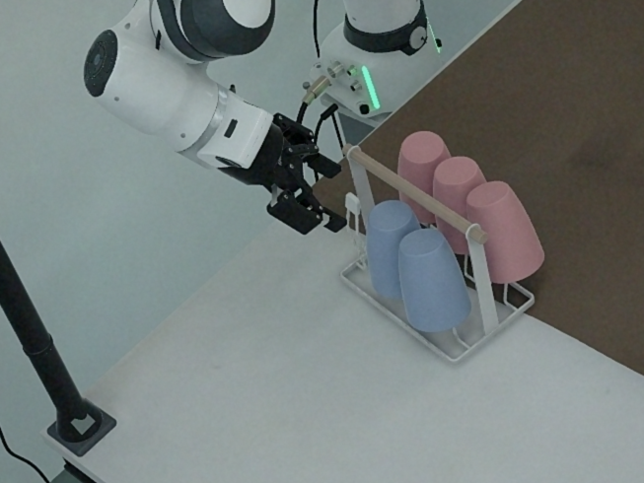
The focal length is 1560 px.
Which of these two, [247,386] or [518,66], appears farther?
[518,66]

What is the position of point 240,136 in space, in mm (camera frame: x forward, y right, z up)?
(1649, -87, 111)

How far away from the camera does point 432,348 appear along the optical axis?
6.210ft

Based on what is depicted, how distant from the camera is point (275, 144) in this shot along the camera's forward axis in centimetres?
172.0

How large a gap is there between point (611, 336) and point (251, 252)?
50.7 centimetres

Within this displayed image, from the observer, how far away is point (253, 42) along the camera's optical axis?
1.618 m

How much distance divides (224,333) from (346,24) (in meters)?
0.581

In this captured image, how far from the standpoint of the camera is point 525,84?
7.231ft

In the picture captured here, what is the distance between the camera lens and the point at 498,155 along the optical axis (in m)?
2.113

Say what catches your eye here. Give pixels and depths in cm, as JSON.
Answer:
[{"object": "blue cup", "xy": [421, 252], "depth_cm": 178.6}, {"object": "white cup rack", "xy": [361, 187], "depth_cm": 195.2}]

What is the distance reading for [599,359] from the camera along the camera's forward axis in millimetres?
1831

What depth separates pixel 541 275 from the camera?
6.370 ft

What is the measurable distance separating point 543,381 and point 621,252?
21.8cm

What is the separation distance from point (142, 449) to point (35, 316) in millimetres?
228

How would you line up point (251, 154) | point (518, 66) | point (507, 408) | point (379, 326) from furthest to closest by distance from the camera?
point (518, 66) → point (379, 326) → point (507, 408) → point (251, 154)

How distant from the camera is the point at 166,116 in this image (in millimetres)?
1640

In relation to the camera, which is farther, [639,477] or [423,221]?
[423,221]

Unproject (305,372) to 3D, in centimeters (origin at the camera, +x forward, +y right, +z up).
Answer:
(191.9, -2.1, -16.1)
